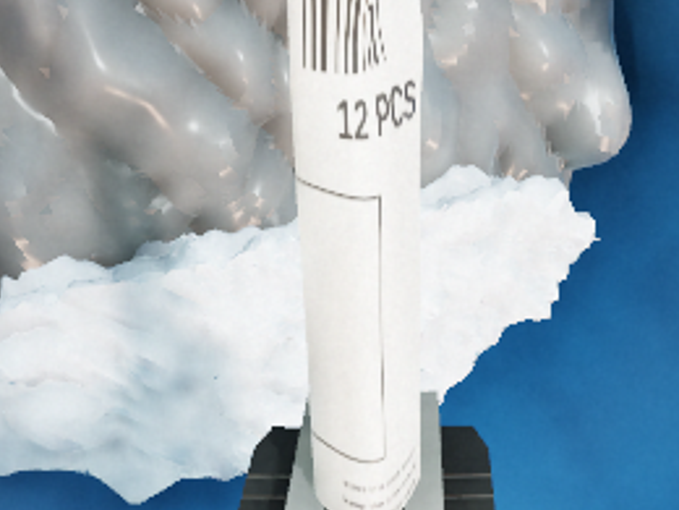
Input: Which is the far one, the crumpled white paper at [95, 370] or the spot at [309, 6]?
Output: crumpled white paper at [95, 370]
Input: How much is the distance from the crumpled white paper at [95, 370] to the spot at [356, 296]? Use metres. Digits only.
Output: 0.192
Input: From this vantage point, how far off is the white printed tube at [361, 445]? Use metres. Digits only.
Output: 0.128
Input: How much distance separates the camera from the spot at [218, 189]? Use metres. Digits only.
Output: 0.293
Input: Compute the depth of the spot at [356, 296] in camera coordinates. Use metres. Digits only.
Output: 0.118
